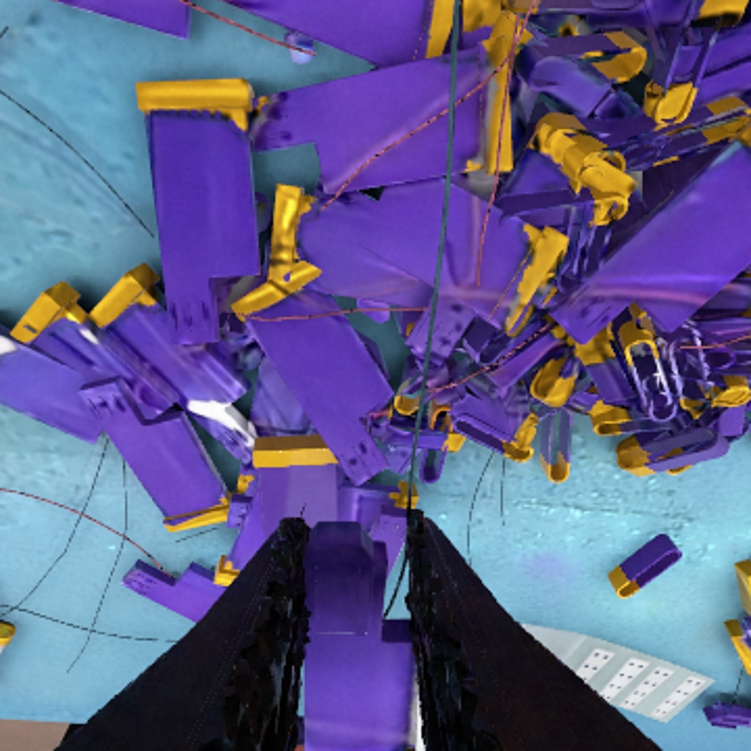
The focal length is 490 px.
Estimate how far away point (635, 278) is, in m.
0.159
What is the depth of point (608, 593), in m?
0.272
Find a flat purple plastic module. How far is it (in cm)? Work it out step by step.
Pixel: (211, 144)
Edge pixels: (194, 79), (205, 342)
Apparent size = sqrt((205 - 194)**2 + (342 - 79)**2) = 263 px
Actual size ~ 8.3 cm
Depth = focal length * actual size / apparent size = 490 * 8.3 / 263 = 15.5 cm
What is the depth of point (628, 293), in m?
0.160
